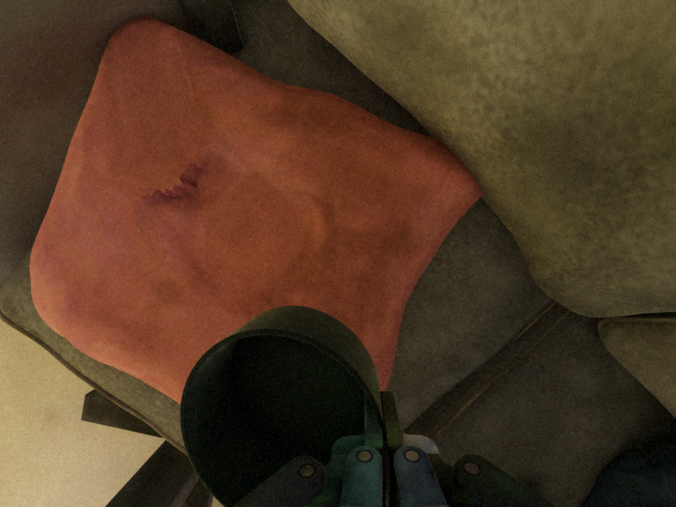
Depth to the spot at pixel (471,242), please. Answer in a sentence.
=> The camera is 39.3 cm from the spot at pixel (471,242).
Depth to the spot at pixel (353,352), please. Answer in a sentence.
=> The camera is 13.4 cm from the spot at pixel (353,352).
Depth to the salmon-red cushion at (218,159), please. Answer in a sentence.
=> The camera is 29.1 cm from the salmon-red cushion at (218,159).
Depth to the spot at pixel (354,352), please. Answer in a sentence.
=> The camera is 13.6 cm from the spot at pixel (354,352).
